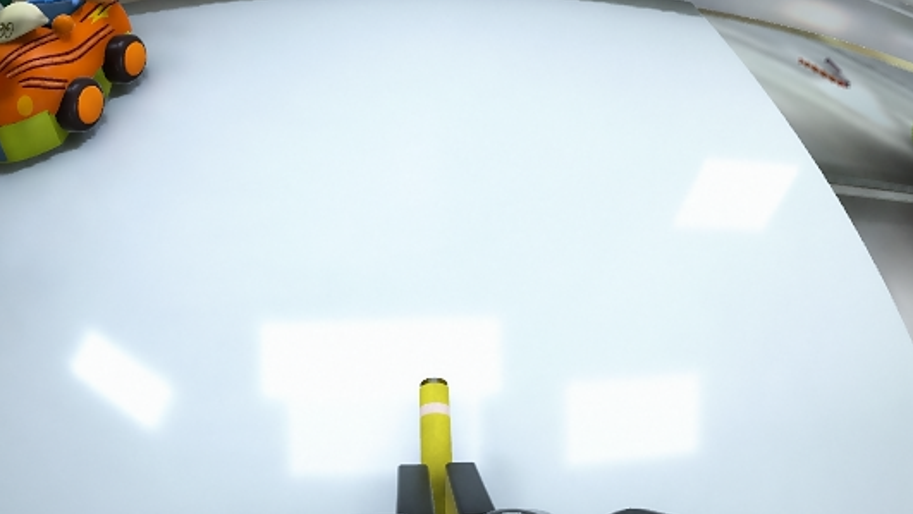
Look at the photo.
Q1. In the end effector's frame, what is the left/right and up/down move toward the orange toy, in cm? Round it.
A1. Left: 20 cm; up: 15 cm

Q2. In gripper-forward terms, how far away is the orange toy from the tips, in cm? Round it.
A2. 9 cm

